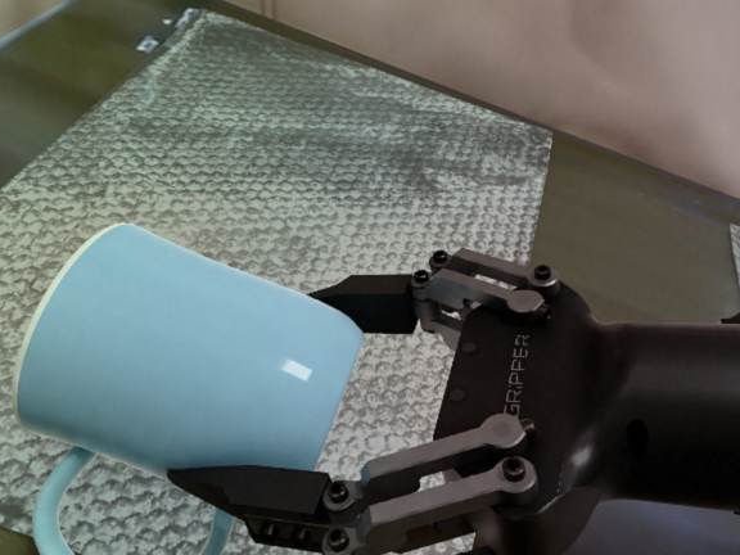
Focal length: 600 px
1. Is the light blue mug located at <225, 380> or the spot at <664, 201> the nearer one?
1: the spot at <664, 201> 2: the light blue mug located at <225, 380>
2: the light blue mug located at <225, 380>
2. Need depth of the spot at <107, 64> from the camera.
1: 17.2 inches 2: 11.2 inches
1: 17.2 inches
3. From the camera, how far is the spot at <215, 321>?
1: 11.0 inches 2: 7.5 inches
2: 7.5 inches
4. In terms of distance to the camera, which is greater: the spot at <140, 34> or the spot at <438, 537>?
1: the spot at <140, 34> 2: the spot at <438, 537>
1: the spot at <140, 34>
5. the camera and the spot at <590, 542> more than 17 inches apart?
1: No 2: Yes
1: No
6. Estimate how far the spot at <590, 542> lies from the light blue mug located at <225, 380> in the physical scene.
1: 3.7 inches 2: 1.7 inches 3: 0.8 inches 4: 8.0 inches
4: 8.0 inches
7. Compute the depth of the spot at <547, 351> in camera coordinates.
1: 27.8 inches 2: 55.0 inches 3: 7.1 inches 4: 14.0 inches
3: 7.1 inches
8. How much is the distance from the spot at <438, 537> to the spot at <107, 64>?
1: 23.0 inches 2: 16.1 inches 3: 11.2 inches
2: 16.1 inches
